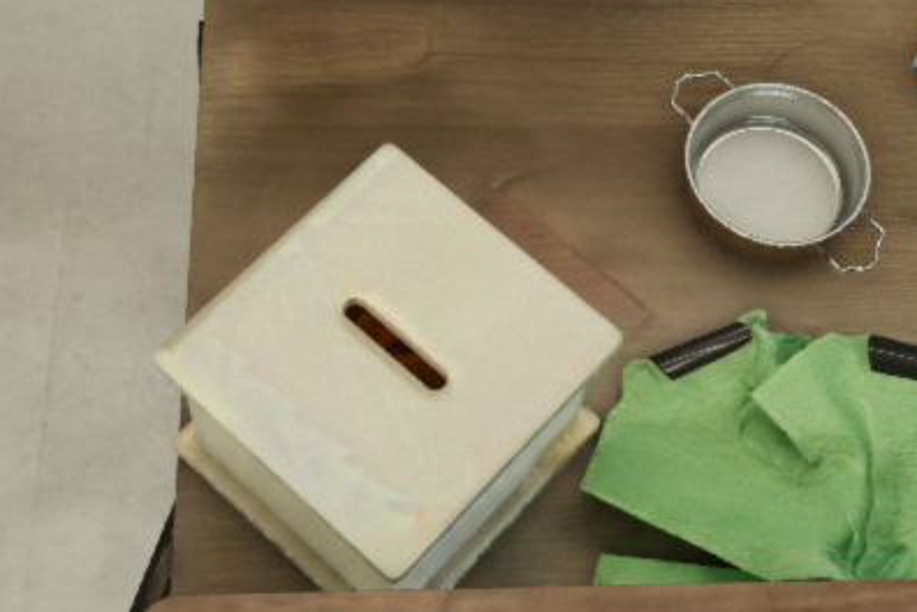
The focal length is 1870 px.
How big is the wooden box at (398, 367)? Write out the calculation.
Physical size ≈ 18.7 cm
Edges: (253, 523), (515, 243)
Size in pixels = √((515 − 253)² + (523 − 243)²) = 383 px
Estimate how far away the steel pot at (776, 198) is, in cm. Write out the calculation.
Physical size ≈ 10.0 cm
Edges: (683, 154), (868, 188)
Size in pixels = √((868 − 683)² + (188 − 154)²) = 188 px
Distance from the camera = focal length × physical size / size in pixels = 1870 × 10.0 / 188 = 99.5 cm
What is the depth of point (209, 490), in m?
0.91
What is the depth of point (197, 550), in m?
0.89
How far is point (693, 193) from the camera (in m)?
1.00
